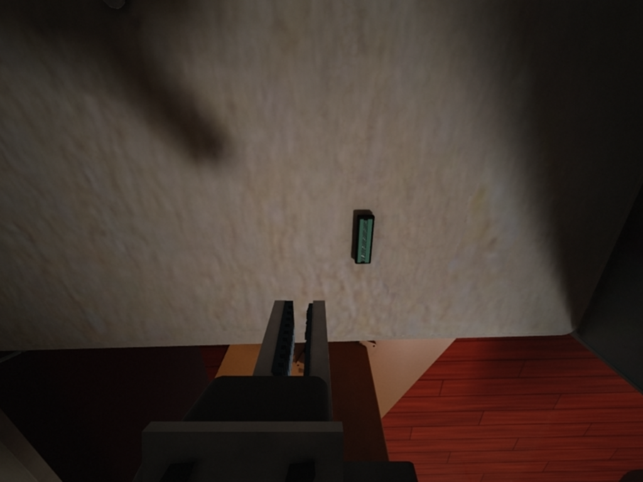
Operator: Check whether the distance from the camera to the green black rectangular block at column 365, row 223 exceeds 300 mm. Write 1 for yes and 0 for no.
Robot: 0
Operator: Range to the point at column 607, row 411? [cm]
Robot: 130.6 cm
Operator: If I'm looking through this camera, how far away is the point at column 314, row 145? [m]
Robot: 0.176 m
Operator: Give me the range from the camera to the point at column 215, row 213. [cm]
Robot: 19.6 cm
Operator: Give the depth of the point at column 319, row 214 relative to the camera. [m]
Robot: 0.197 m
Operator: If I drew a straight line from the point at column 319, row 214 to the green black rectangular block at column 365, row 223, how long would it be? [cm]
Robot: 3.4 cm
